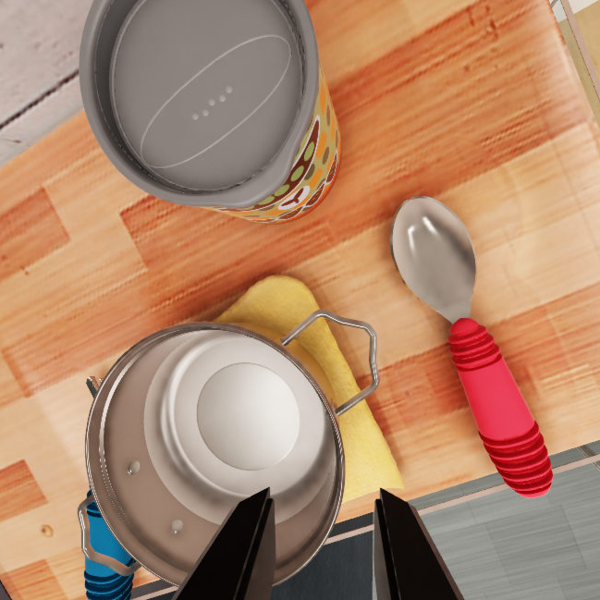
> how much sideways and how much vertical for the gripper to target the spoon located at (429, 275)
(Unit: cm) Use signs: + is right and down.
+4.5, -6.9
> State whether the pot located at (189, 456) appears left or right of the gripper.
left
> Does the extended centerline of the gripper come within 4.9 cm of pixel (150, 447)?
nope
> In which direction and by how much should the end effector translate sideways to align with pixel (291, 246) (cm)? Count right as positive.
-1.9
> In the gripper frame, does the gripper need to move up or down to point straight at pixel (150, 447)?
down
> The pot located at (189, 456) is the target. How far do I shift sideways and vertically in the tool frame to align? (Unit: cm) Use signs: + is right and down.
-7.0, +2.1
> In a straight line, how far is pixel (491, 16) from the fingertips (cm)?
19.6
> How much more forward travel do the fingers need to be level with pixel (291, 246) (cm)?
6.6
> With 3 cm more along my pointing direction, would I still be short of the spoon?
yep
